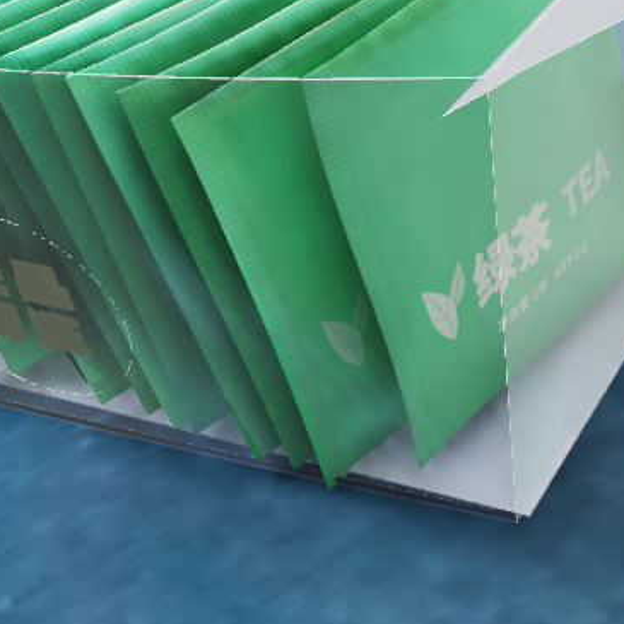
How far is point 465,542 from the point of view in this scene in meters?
0.300

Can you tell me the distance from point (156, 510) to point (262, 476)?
23 mm

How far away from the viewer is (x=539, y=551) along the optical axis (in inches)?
11.56

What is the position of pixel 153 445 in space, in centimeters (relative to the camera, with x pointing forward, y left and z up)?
(34.4, 3.5, -2.9)

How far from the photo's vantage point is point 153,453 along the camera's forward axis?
1.119 ft

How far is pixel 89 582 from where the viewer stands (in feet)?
1.023

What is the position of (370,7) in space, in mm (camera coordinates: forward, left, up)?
(308, -12, 60)

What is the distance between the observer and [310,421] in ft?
1.025

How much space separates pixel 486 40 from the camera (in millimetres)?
298

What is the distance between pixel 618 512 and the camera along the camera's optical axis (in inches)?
11.73

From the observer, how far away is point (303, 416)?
0.311 metres

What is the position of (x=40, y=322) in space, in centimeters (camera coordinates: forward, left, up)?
(33.6, 5.8, -0.2)

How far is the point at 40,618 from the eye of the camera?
0.306m
